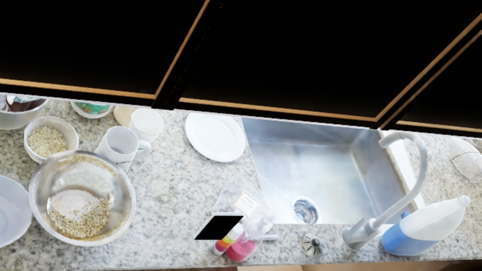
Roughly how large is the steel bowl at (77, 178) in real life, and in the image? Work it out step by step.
Physical size ~ 24.3 cm
Edge pixels: (44, 160), (119, 235)
Apparent size = sqrt((119 - 44)**2 + (235 - 160)**2) = 106 px
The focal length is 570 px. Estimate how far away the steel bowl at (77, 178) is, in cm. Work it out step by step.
Depth = focal length * physical size / apparent size = 570 * 24.3 / 106 = 130.7 cm
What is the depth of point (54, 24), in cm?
68.3
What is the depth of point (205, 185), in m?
1.538
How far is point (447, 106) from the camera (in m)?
1.018
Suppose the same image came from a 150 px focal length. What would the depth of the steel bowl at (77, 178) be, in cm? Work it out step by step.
Depth = focal length * physical size / apparent size = 150 * 24.3 / 106 = 34.4 cm
